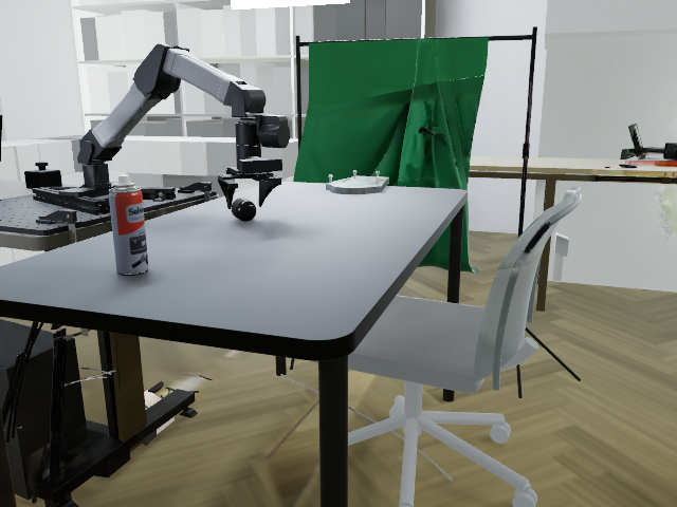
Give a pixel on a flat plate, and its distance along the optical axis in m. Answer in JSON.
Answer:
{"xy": [364, 187], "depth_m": 1.807}

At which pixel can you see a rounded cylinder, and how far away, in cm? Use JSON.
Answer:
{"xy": [239, 211], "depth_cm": 140.0}

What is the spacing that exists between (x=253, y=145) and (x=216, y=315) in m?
0.61

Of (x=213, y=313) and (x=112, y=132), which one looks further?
(x=112, y=132)

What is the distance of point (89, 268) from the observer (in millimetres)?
1038

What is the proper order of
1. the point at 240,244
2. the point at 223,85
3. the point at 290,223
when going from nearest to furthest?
1. the point at 240,244
2. the point at 223,85
3. the point at 290,223

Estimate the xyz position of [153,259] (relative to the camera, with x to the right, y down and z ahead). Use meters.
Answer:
(-0.341, 0.011, 1.097)

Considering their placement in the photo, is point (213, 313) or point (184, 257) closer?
point (213, 313)

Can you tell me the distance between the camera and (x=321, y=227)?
1.36 meters

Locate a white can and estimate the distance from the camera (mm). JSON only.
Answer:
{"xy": [128, 198], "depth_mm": 963}

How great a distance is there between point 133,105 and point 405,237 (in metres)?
0.73

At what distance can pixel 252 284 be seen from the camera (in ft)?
3.10

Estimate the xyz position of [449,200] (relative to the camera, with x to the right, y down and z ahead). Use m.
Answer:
(0.318, -0.154, 1.707)

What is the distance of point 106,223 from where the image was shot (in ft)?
4.56

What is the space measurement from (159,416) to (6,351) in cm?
48.3

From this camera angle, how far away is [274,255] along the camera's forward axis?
1122 millimetres

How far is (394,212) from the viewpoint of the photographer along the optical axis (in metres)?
1.52

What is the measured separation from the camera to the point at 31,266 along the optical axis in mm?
1052

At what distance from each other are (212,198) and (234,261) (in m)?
0.73

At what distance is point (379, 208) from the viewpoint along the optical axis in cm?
158.3
